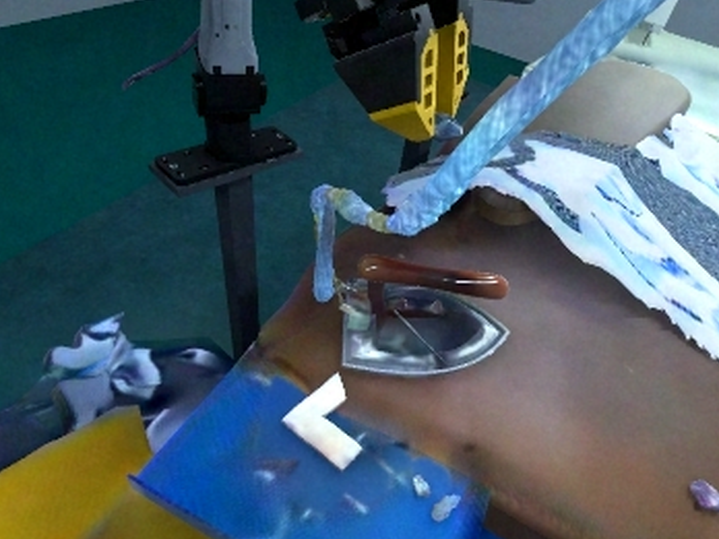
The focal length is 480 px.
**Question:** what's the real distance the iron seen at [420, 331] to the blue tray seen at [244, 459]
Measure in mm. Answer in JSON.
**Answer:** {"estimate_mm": 213}

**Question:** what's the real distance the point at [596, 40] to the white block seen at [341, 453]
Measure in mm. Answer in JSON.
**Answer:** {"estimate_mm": 370}

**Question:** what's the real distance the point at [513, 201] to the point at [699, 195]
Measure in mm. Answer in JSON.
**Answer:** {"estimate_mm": 406}

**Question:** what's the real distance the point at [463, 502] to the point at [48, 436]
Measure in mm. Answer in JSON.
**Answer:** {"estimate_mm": 620}

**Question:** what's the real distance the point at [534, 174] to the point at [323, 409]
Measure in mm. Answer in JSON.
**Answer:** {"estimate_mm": 424}

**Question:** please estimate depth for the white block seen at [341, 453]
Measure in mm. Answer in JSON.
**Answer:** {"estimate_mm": 432}

